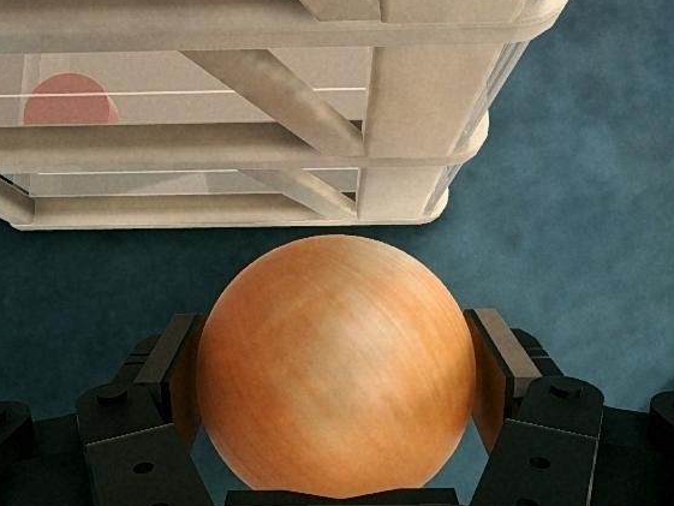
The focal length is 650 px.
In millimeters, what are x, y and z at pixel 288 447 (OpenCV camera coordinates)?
(-9, 36, 119)

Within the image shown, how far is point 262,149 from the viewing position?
0.539ft

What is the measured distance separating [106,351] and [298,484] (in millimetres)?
124

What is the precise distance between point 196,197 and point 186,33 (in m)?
0.126

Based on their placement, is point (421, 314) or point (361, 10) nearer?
point (361, 10)

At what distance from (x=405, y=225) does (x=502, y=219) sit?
3.5cm

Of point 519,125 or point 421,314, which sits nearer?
point 421,314

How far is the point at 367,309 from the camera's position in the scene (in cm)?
12.2

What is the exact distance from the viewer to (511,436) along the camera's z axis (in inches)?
3.46

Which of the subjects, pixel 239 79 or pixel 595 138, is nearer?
pixel 239 79

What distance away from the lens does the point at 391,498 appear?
87 millimetres

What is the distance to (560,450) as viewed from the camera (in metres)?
0.085

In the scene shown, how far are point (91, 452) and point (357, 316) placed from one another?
0.174 ft

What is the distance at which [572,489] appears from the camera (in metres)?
0.077

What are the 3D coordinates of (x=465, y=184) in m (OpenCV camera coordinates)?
(0.046, -0.025, 0.235)

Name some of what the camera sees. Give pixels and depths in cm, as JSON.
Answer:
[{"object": "orange ball", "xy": [334, 376], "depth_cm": 11.7}]

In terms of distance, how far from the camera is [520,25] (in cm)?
10.4

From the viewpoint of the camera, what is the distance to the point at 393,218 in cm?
22.3
